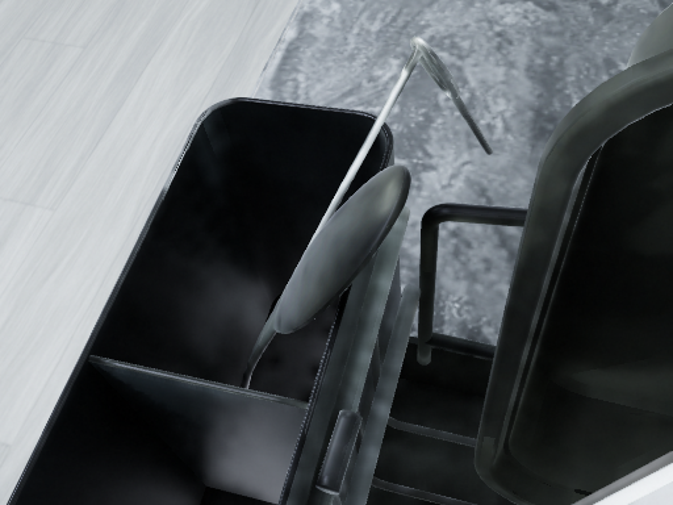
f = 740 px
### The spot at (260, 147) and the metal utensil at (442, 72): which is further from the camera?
The spot at (260, 147).

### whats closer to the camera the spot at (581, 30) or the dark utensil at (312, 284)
The dark utensil at (312, 284).

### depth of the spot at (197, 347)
0.241 m.

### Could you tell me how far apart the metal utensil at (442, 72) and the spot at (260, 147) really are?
0.074 m.

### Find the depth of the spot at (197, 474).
0.253 m.

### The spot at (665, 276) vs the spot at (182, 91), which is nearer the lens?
The spot at (665, 276).

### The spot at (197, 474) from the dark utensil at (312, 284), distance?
0.108 m.

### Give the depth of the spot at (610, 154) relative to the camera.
0.170 m.

